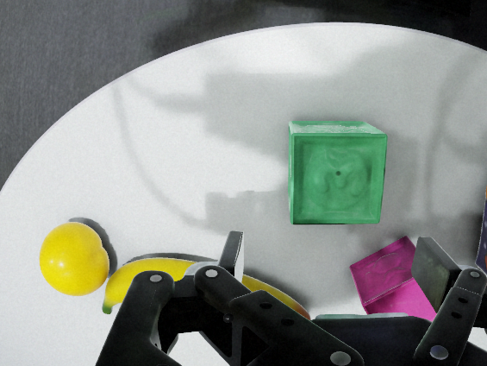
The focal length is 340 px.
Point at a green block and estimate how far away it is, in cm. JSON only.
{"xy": [326, 169], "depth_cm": 18.6}
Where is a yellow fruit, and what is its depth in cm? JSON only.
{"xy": [71, 250], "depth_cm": 22.5}
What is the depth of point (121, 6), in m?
0.870
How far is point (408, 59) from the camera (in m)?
0.213
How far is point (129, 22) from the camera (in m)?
0.884
